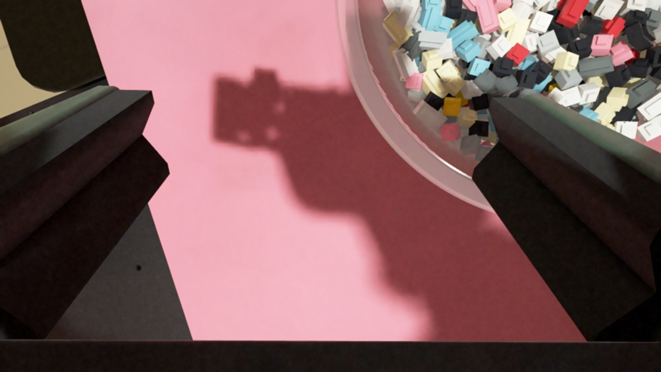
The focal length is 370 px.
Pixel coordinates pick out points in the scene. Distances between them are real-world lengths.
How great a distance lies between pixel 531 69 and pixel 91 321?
84.3 cm

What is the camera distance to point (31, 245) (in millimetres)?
54

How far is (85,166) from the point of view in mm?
62

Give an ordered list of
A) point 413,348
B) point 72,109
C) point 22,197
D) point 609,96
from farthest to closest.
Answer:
point 609,96
point 72,109
point 22,197
point 413,348

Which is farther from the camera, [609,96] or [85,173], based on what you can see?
[609,96]

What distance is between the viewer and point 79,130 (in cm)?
6.2

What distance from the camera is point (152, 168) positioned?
86 mm

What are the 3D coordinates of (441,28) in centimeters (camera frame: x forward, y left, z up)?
(15.9, -4.8, 6.8)

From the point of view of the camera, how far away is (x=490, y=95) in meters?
0.159

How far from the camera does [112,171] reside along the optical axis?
0.243 ft

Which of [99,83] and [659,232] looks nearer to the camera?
[659,232]

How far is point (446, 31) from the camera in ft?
0.521

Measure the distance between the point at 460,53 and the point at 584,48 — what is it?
48 mm

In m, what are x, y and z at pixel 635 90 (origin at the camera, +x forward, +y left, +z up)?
(0.145, -0.120, 0.037)

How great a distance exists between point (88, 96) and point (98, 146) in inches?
0.72

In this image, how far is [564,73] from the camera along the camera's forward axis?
0.152m

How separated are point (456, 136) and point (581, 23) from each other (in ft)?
0.227

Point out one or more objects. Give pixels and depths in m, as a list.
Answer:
- loose tiny toy brick (577, 10): 0.145 m
